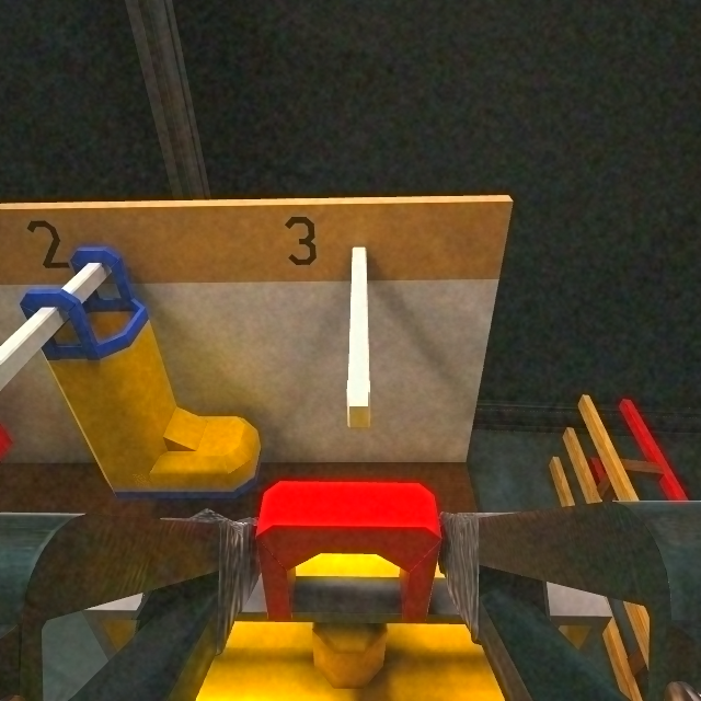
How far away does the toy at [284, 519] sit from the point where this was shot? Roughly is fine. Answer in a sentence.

The estimated depth of the toy at [284, 519] from the camera is 10 centimeters.

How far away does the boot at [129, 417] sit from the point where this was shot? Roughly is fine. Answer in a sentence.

Relative to the camera, the boot at [129, 417] sits at a depth of 27 centimeters.

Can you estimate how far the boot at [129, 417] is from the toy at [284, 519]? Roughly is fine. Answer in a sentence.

The Euclidean distance from the toy at [284, 519] to the boot at [129, 417] measures 21 centimeters.

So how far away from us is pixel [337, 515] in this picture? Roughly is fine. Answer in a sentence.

Pixel [337, 515] is at a depth of 10 centimeters.

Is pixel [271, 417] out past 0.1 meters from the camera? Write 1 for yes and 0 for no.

1

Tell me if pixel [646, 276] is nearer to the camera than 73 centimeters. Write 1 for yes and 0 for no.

1

